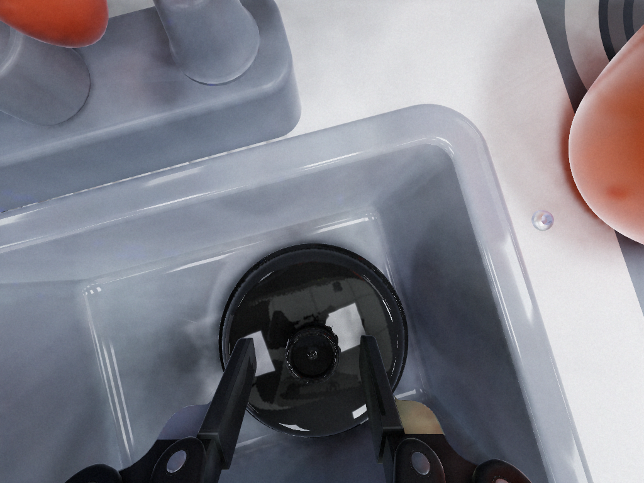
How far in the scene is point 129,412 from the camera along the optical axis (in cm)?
14.3

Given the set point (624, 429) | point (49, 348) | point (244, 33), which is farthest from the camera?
point (49, 348)

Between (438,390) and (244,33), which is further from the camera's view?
(438,390)

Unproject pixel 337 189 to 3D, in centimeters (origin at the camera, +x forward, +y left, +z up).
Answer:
(10.1, -0.7, 2.5)

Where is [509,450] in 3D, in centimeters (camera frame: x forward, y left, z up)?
(8.7, -7.6, -8.5)

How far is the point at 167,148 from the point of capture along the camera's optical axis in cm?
6.9

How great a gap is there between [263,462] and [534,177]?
208 millimetres

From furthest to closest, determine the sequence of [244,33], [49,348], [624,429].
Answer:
[49,348], [624,429], [244,33]

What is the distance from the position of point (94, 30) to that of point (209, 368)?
6.71 inches

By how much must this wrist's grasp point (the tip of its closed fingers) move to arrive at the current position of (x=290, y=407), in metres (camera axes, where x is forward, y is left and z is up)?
(0.019, 0.012, -0.044)

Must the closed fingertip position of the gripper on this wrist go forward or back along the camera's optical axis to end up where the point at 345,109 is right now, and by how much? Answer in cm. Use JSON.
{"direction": "back", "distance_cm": 2.3}

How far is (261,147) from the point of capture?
0.250ft

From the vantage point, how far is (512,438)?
84 mm

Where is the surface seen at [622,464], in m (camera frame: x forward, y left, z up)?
(0.075, -0.105, -0.078)

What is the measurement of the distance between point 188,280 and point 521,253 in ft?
0.59

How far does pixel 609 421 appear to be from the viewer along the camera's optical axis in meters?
0.07

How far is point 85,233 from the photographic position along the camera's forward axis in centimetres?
7.7

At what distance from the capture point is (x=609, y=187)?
0.204ft

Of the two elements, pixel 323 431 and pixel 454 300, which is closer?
pixel 454 300

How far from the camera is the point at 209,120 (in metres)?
0.06

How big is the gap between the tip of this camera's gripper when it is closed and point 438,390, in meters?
0.09

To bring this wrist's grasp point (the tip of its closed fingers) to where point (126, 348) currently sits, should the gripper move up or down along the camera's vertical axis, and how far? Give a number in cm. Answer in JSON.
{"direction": "down", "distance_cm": 2.1}

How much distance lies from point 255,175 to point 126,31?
4.9cm

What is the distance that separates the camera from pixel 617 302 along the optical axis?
0.08m

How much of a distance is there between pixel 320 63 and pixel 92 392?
22.4 cm

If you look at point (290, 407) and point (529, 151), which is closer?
point (529, 151)

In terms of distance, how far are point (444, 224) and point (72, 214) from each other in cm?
14.1
